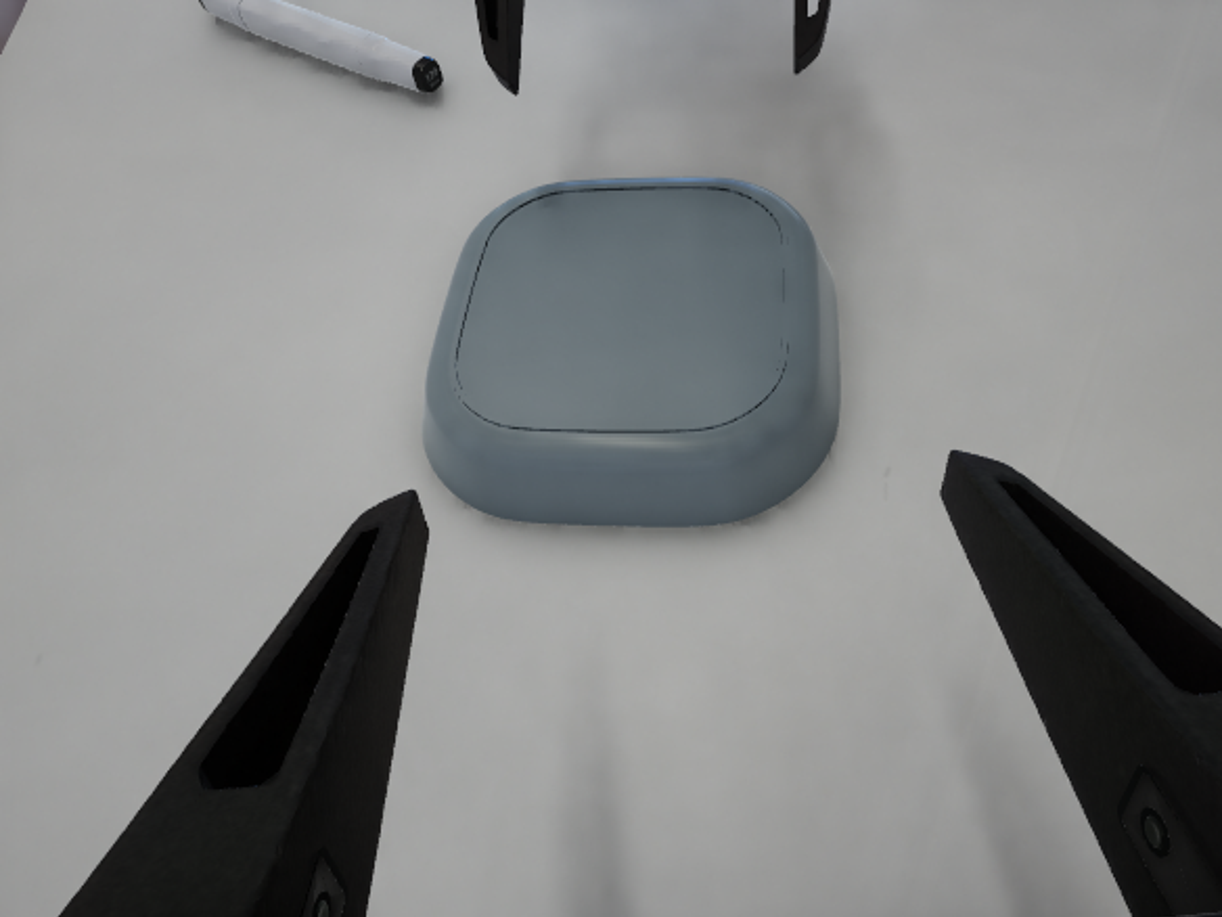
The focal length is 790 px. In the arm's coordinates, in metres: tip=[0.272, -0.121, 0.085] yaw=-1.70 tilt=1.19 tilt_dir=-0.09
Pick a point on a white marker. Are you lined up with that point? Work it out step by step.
White marker: at (304, 21)
Where the gripper would land if lowered straight down: (713, 676)
Error right in the picture: about -0.146 m
Error up in the picture: about 0.309 m
Picture right, in the arm's axes = (cos(yaw), sin(yaw)) = (cos(-1.70), sin(-1.70)) = (-0.129, -0.992)
Picture up, in the arm's axes = (-sin(yaw), cos(yaw)) = (0.992, -0.129)
Move = error right * picture right + error up * picture up = -0.146 * (-0.129, -0.992) + 0.309 * (0.992, -0.129) = (0.325, 0.105) m
Target = tip + move = (0.272, -0.121) + (0.325, 0.105) = (0.597, -0.016) m
Distance to move = sqrt(0.325^2 + 0.105^2) = 0.342 m
Lined up (within 0.02 m)? 0.342 >= 0.02, so no
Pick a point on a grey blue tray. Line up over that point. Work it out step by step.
Grey blue tray: at (586, 377)
Where the gripper would land if lowered straight down: (713, 676)
Error right in the picture: about -0.026 m
Error up in the picture: about 0.082 m
Picture right, in the arm's axes = (cos(yaw), sin(yaw)) = (cos(-1.70), sin(-1.70)) = (-0.129, -0.992)
Picture up, in the arm's axes = (-sin(yaw), cos(yaw)) = (0.992, -0.129)
Move = error right * picture right + error up * picture up = -0.026 * (-0.129, -0.992) + 0.082 * (0.992, -0.129) = (0.085, 0.015) m
Target = tip + move = (0.272, -0.121) + (0.085, 0.015) = (0.357, -0.106) m
Distance to move = sqrt(0.085^2 + 0.015^2) = 0.086 m
Already lined up (within 0.02 m)? 0.086 >= 0.02, so no
